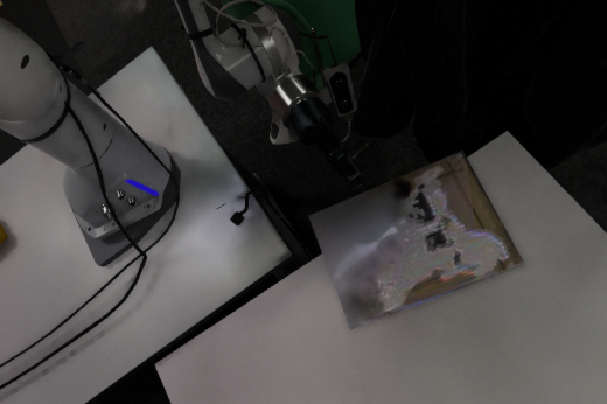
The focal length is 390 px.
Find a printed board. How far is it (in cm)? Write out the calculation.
Pixel: (397, 231)
Edge pixels: (329, 269), (493, 207)
Apparent span = sqrt((493 - 329)^2 + (269 - 207)^2) = 175 px
Actual span: about 28.7 cm
Depth = focal length * actual span / apparent span = 390 * 28.7 / 175 = 64.0 cm
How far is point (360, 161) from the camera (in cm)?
151.5
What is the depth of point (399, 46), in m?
0.804
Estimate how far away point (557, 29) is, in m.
0.563
